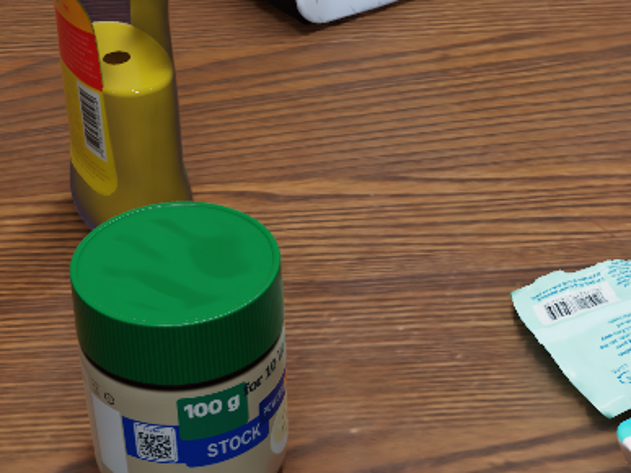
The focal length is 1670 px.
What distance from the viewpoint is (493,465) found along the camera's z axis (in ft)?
1.874

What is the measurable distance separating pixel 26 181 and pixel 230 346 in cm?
23.8

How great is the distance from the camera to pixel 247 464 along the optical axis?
0.545 meters

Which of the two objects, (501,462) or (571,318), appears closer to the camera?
(501,462)

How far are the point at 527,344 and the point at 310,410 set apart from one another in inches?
3.47

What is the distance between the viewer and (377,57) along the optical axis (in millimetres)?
803

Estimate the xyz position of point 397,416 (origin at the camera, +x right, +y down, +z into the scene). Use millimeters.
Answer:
(29, 64, 593)

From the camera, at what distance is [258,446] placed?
21.44 inches

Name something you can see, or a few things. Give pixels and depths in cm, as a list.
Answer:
- jar (237, 415): 53.0 cm

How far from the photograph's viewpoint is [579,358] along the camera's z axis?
0.602 meters

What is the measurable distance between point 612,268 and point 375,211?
10.9 centimetres

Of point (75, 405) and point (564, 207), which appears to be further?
point (564, 207)

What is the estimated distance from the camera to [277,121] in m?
0.758

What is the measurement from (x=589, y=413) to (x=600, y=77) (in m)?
0.239

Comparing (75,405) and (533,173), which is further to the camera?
(533,173)

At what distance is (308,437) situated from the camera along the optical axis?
58.5cm

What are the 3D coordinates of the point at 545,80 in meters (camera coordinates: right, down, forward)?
(0.108, -0.073, 0.782)

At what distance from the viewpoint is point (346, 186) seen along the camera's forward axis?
71.3cm
